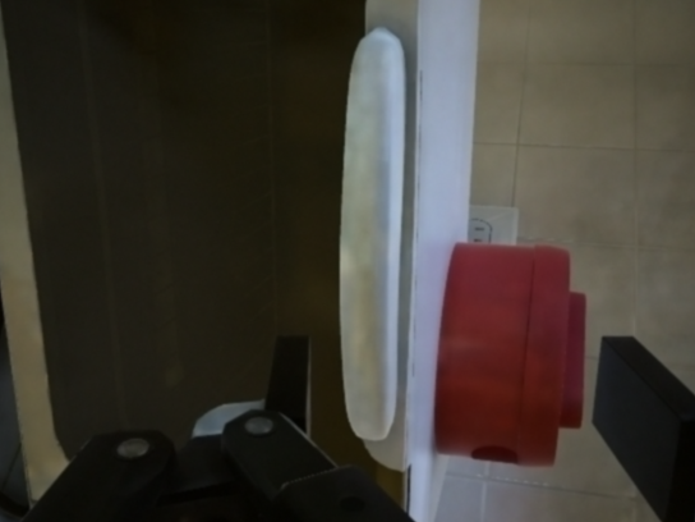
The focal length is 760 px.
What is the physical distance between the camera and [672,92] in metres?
0.756

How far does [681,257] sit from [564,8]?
1.096 ft

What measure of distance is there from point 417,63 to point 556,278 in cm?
16.4

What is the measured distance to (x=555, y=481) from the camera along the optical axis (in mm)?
585

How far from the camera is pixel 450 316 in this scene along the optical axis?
14.70 inches

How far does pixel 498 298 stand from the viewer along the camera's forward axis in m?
0.372

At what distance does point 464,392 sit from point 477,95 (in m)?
0.495

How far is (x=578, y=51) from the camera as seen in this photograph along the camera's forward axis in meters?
0.804

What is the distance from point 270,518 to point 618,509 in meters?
0.535

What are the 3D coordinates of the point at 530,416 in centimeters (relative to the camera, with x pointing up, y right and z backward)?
(-7.5, 8.8, -36.4)

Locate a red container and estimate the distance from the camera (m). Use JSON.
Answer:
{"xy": [519, 301], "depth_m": 0.370}

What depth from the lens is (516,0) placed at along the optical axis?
2.816ft

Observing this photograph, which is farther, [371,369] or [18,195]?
[18,195]

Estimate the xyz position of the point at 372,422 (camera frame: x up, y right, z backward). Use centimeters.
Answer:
(-5.8, 0.9, -27.2)

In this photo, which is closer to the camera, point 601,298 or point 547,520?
point 547,520

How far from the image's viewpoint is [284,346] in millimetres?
155

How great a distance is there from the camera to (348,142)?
239 millimetres

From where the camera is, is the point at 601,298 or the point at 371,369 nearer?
the point at 371,369
